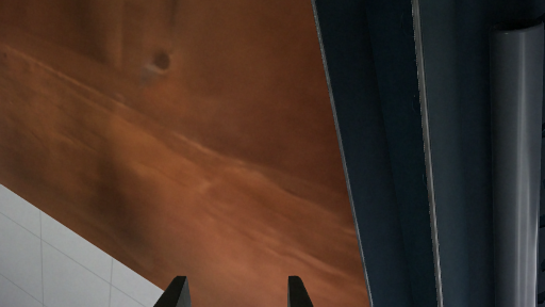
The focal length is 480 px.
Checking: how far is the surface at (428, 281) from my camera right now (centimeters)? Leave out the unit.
26.7

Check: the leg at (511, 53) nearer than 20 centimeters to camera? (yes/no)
yes

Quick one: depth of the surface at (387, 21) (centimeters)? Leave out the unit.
22.8

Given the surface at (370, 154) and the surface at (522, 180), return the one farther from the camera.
surface at (370, 154)

